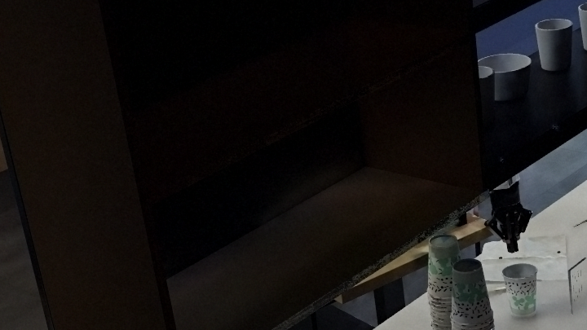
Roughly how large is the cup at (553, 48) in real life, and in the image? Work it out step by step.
Real size ≈ 12.4 cm
Edge pixels: (553, 18), (553, 70)
Size in the image = 70 - 18 = 52 px
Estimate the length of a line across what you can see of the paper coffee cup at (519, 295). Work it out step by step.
Real size ≈ 13.9 cm
Edge pixels: (519, 263), (519, 318)
Size in the image = 318 - 263 = 55 px
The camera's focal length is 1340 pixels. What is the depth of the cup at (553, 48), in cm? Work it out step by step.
Distance from the camera = focal length × real size / size in the image = 1340 × 12.4 / 52 = 319.5 cm
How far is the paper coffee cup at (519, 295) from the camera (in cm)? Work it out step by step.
Distance from the camera = focal length × real size / size in the image = 1340 × 13.9 / 55 = 338.7 cm
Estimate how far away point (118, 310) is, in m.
2.063
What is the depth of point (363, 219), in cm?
252.7
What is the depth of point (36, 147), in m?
2.029
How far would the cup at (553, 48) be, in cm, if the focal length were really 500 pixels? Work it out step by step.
Distance from the camera = focal length × real size / size in the image = 500 × 12.4 / 52 = 119.2 cm
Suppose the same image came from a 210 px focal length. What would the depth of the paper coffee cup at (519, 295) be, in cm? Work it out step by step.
Distance from the camera = focal length × real size / size in the image = 210 × 13.9 / 55 = 53.1 cm
